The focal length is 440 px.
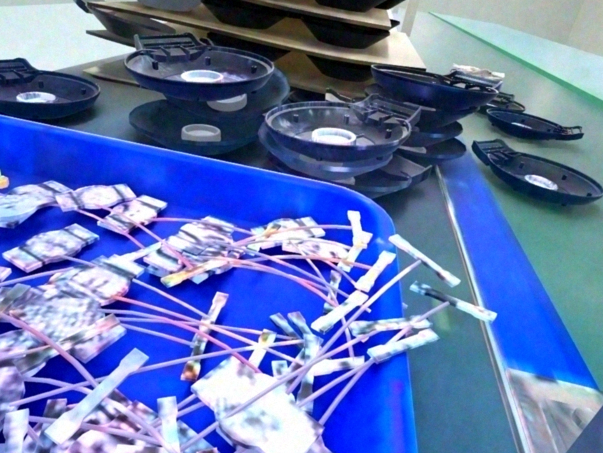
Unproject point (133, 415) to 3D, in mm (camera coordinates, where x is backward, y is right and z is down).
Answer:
(-120, -46, 52)

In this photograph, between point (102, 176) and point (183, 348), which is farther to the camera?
point (102, 176)

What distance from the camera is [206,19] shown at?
50.7 centimetres

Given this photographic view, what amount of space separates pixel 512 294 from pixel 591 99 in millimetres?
1035

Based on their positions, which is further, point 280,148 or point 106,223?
point 280,148

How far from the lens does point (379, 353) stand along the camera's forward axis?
5.85 inches

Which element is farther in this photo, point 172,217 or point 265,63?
point 265,63

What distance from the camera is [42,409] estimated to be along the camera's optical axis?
0.484 feet

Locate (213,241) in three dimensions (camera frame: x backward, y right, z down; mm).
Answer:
(-220, -45, 7)

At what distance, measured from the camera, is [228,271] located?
230mm

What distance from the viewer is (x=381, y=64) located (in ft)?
1.468

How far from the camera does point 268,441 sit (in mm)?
126

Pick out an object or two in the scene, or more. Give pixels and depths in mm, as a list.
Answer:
- wired component (114, 279): 190 mm

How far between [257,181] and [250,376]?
0.485 feet

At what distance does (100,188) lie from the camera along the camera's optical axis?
0.842 ft

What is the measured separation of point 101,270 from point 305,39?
40.5cm

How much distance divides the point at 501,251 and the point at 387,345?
0.592ft

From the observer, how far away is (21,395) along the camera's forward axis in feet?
0.415
